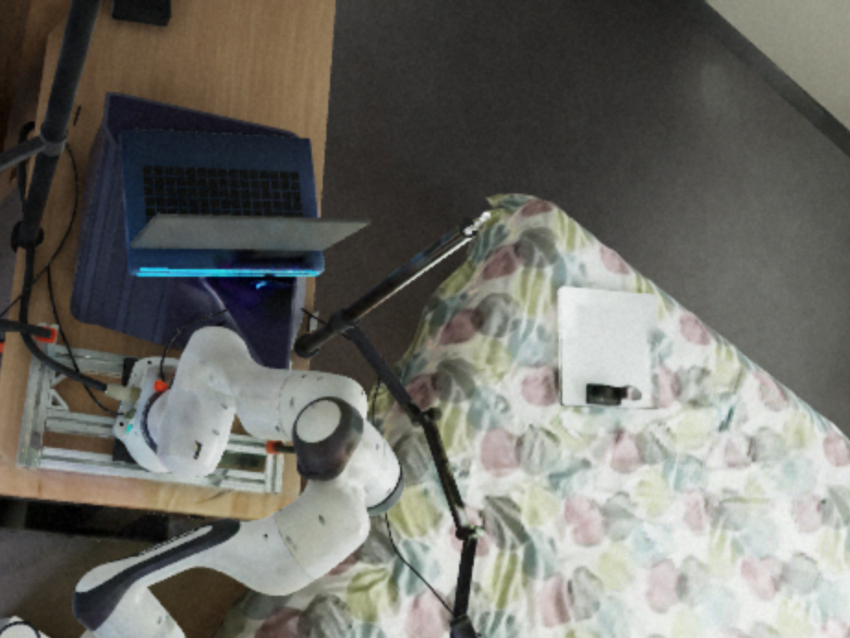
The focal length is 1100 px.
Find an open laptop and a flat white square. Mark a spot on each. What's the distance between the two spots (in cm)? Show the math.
Open laptop: pixel (209, 233), depth ≈ 186.2 cm
Flat white square: pixel (578, 354), depth ≈ 292.1 cm
Gap in the image plane ≈ 86.3 cm
Depth gap = 292.1 − 186.2 = 105.9 cm
Total distance = √(gap in the image plane² + depth gap²) = √(86.3² + 105.9²) = 136.6 cm
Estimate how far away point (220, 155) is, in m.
2.046
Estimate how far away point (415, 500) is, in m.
2.717
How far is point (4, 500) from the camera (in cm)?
265.7
